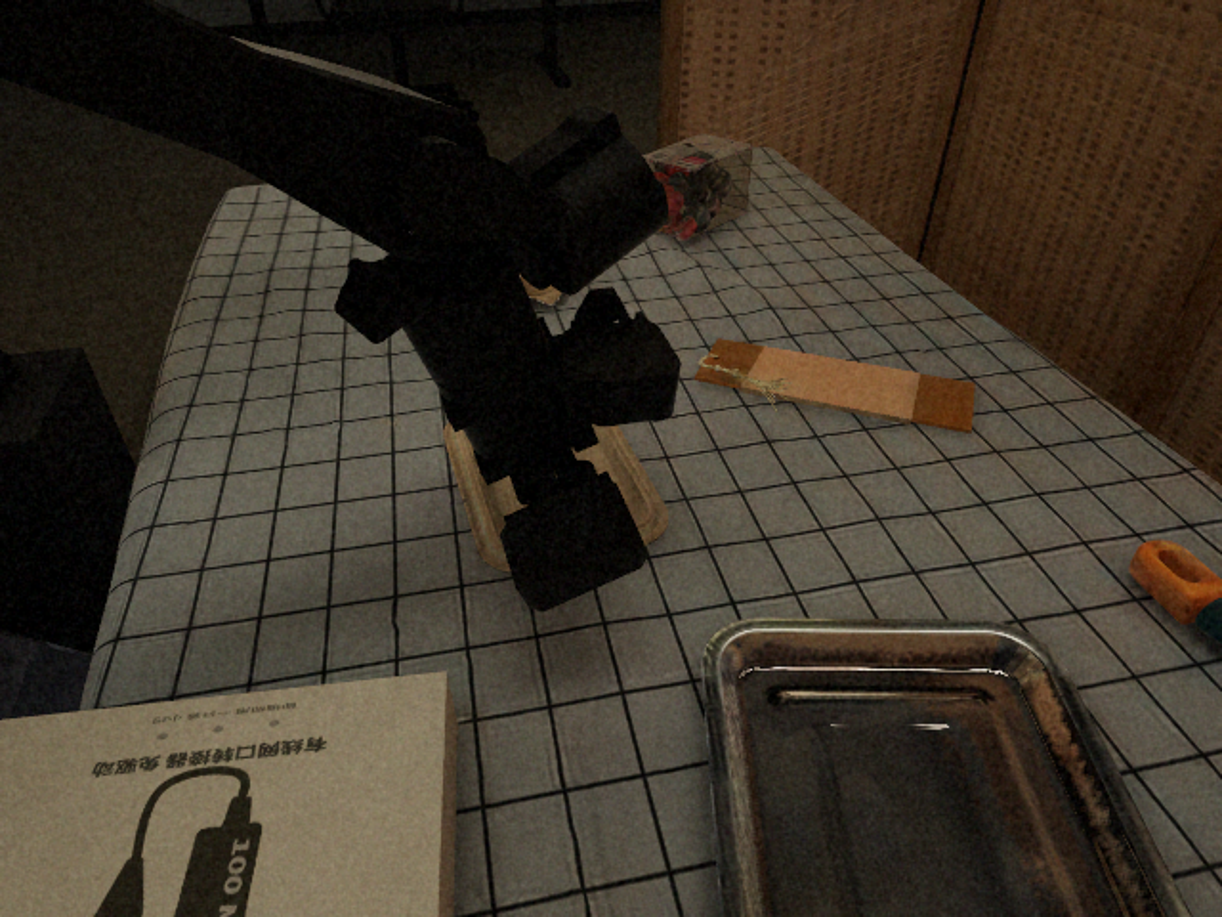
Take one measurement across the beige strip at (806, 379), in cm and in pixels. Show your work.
True size ≈ 21.3 cm
Edges: (699, 360), (973, 409)
Size in the image = √((973 - 699)² + (409 - 360)²) = 278 px
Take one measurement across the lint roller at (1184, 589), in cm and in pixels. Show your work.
True size ≈ 3.4 cm
Edges: (1166, 609), (1206, 567)
Size in the image = √((1206 - 1166)² + (609 - 567)²) = 58 px
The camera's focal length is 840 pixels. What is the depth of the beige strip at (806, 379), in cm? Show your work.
Depth = focal length · true size / size in the image = 840 · 21.3 / 278 = 64.4 cm
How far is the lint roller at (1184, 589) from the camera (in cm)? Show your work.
Depth = focal length · true size / size in the image = 840 · 3.4 / 58 = 49.2 cm
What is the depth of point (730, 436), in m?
0.616
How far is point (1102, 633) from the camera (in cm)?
46.8
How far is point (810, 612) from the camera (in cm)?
48.1
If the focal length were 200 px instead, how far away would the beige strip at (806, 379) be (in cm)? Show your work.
Depth = focal length · true size / size in the image = 200 · 21.3 / 278 = 15.3 cm
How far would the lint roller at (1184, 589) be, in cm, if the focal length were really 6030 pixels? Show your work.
Depth = focal length · true size / size in the image = 6030 · 3.4 / 58 = 353.5 cm
